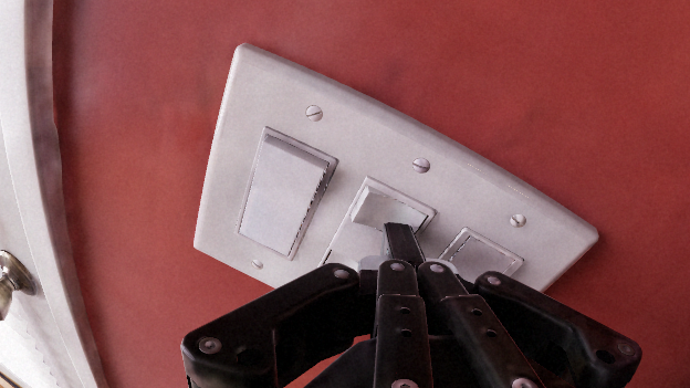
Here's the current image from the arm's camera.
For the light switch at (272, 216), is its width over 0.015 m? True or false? true
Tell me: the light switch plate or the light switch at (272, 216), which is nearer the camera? the light switch plate
